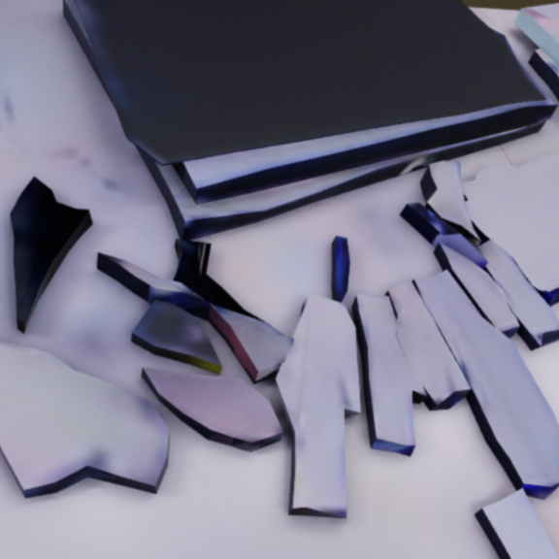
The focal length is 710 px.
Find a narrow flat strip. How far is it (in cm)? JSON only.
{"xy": [425, 338], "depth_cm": 92.9}
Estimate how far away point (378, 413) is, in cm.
83.5
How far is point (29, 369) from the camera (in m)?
0.760
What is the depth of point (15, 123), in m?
0.997
